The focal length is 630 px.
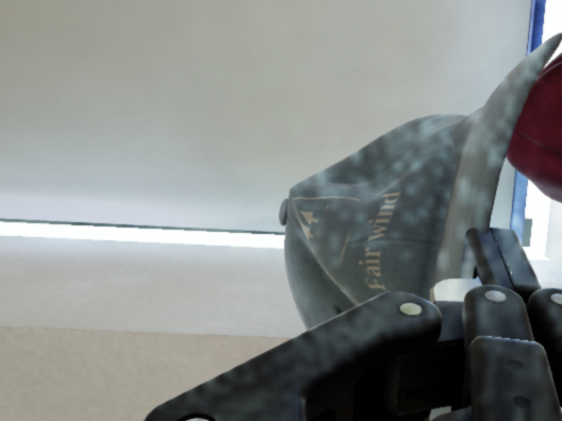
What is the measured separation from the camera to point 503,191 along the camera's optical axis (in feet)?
2.60

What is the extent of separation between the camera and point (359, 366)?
102 millimetres

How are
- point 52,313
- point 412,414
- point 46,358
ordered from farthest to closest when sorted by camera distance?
1. point 52,313
2. point 46,358
3. point 412,414

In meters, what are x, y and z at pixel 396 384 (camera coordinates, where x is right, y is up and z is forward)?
(0.022, -0.033, 0.114)

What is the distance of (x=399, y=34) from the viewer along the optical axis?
78.4 centimetres

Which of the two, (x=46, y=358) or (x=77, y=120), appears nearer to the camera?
(x=46, y=358)

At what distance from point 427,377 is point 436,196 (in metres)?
0.14

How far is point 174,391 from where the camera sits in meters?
0.48

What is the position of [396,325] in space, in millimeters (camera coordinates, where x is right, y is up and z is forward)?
(21, -21, 109)

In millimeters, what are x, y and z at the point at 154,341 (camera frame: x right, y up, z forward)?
(-91, -98, 476)

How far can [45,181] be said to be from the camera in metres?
0.85

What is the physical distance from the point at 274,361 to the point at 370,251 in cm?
15.3

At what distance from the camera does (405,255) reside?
240mm

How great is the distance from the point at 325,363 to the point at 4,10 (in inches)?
33.45

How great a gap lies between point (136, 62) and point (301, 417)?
2.578 feet

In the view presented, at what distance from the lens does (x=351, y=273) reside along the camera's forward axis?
25.5 centimetres

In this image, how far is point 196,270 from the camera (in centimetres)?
67.5

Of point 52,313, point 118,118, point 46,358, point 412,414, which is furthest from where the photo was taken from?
point 118,118

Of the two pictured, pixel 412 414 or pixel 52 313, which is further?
pixel 52 313

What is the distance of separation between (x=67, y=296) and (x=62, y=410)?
0.11m

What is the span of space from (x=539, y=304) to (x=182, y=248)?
699 millimetres

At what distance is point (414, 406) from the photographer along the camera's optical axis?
0.381 ft
